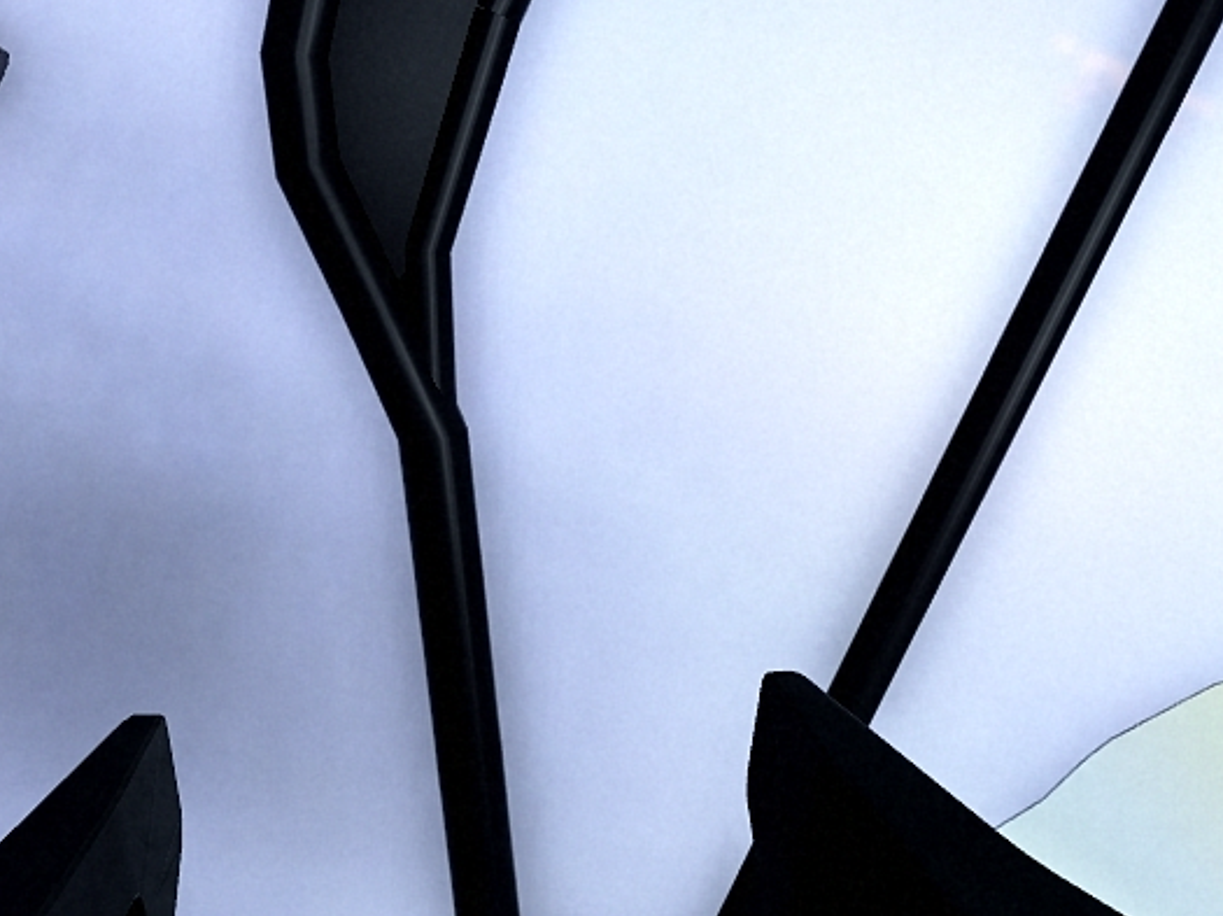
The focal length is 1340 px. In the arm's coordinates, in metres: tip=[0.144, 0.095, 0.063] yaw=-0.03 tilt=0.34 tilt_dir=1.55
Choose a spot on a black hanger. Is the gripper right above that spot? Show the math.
Black hanger: at (362, 157)
Where the gripper would land: (451, 439)
Gap right in the picture: about -0.014 m
Gap up in the picture: about 0.049 m
Picture right, in the arm's axes = (cos(yaw), sin(yaw)) = (cos(-0.03), sin(-0.03)) = (1.000, -0.030)
Picture up, in the arm's axes = (-sin(yaw), cos(yaw)) = (0.030, 1.000)
Move = gap right * picture right + gap up * picture up = -0.014 * (1.000, -0.030) + 0.049 * (0.030, 1.000) = (-0.013, 0.049) m
Goal = tip + move = (0.144, 0.095) + (-0.013, 0.049) = (0.131, 0.144) m
Length of the move = sqrt((-0.013)^2 + 0.049^2) = 0.051 m
Lined up (within 0.02 m)? 0.051 >= 0.02, so no
